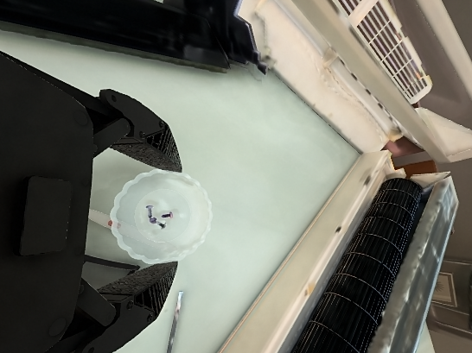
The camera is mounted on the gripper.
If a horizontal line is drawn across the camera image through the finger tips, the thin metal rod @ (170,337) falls below it.
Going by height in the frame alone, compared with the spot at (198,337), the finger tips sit higher.
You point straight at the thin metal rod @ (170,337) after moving 1.4 inches to the left and 5.9 inches down.
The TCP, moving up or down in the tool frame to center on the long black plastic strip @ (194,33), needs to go 10.0 inches up.
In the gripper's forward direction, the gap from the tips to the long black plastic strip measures 1.7 inches.
